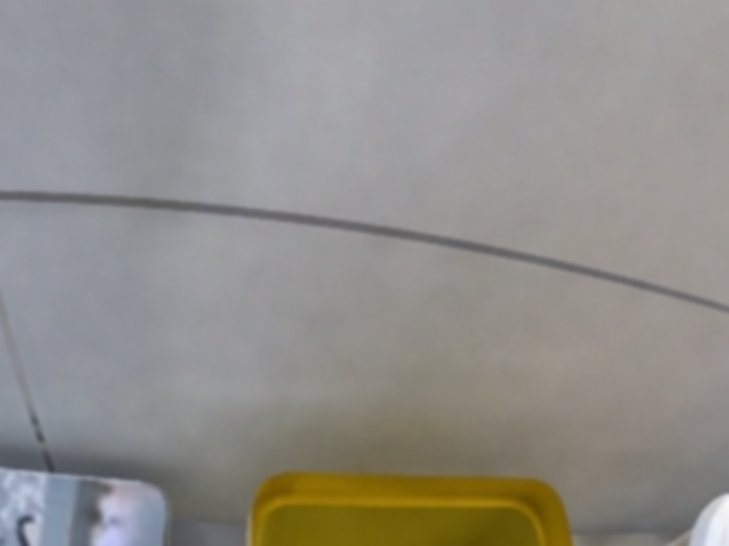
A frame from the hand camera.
Find the depth of the point at x=510, y=523. 21 cm
Determine whether the point at x=105, y=501 is positioned at a distance of less than 13 cm from the camera. True or false? False
What's the distance from my viewpoint to the point at x=392, y=477? 18 cm
In this picture, how far from the camera is the point at x=305, y=479? 18 cm
